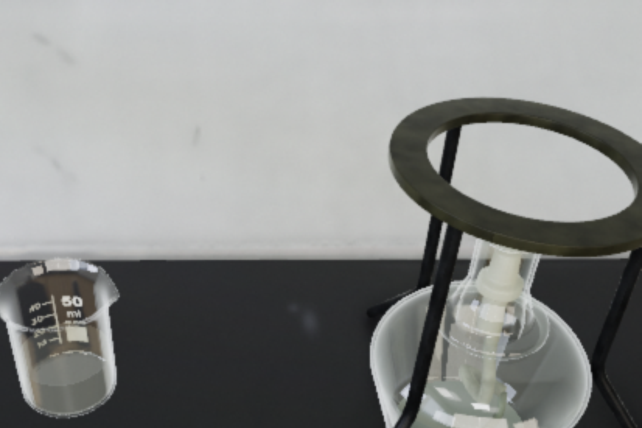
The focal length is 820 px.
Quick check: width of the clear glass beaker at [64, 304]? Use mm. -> About 47 millimetres.
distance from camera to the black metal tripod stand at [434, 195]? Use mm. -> About 277 millimetres.
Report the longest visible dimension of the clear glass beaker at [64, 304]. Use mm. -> About 75 millimetres.
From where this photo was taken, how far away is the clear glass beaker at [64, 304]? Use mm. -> About 400 millimetres.
